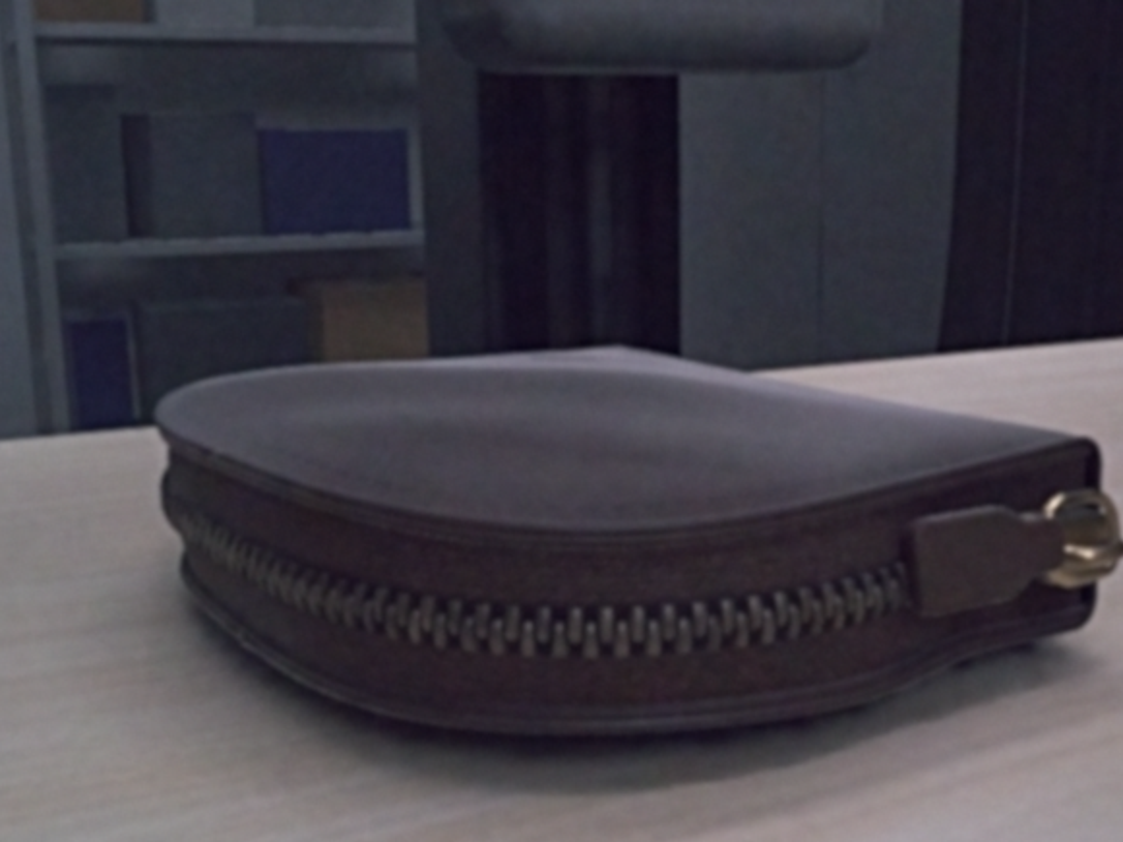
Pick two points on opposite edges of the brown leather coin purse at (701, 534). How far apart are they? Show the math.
Actual size ~ 10.7 cm
Edge pixels: (178, 568), (1117, 508)
Size in pixels = sqrt((1117 - 178)**2 + (568 - 508)**2) = 941 px
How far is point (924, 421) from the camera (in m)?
0.178
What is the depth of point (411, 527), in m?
0.141
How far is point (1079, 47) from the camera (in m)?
1.772
